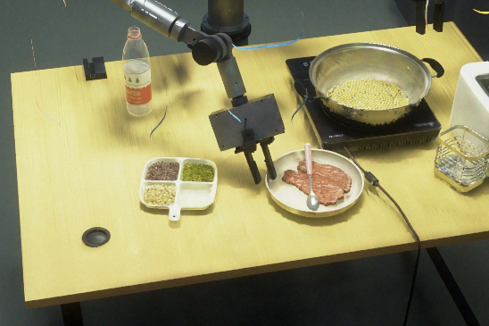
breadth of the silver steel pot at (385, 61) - 0.27 m
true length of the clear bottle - 0.22 m
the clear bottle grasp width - 0.06 m
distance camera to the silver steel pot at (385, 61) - 2.20 m
